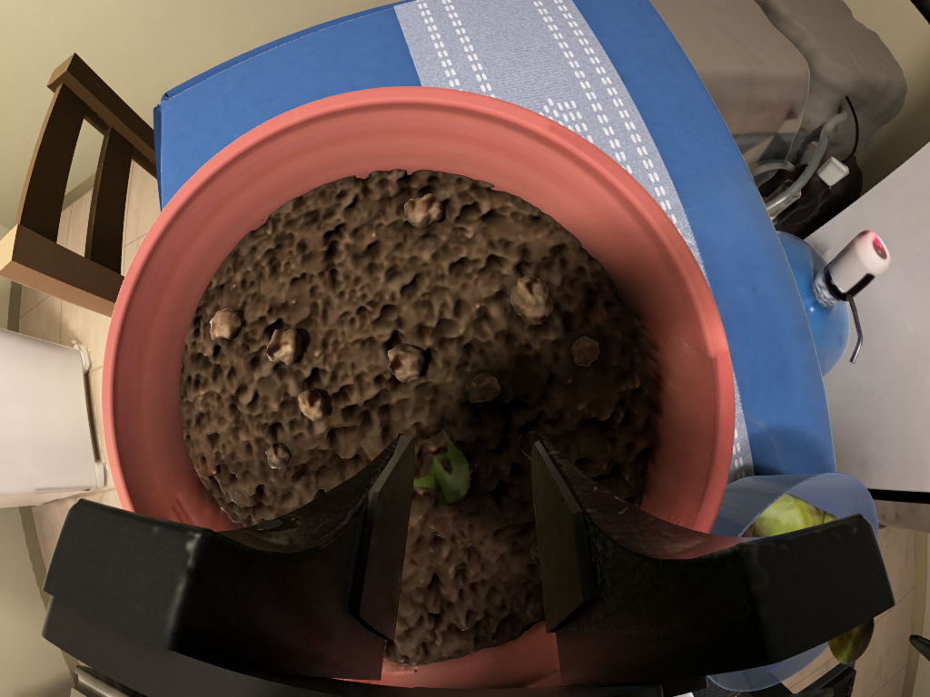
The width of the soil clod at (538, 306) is 2.2 cm.
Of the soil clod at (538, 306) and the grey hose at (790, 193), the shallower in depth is the soil clod.
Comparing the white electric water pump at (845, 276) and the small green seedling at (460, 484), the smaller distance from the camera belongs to the small green seedling.
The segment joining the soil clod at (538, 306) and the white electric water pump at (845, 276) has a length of 55.0 cm.
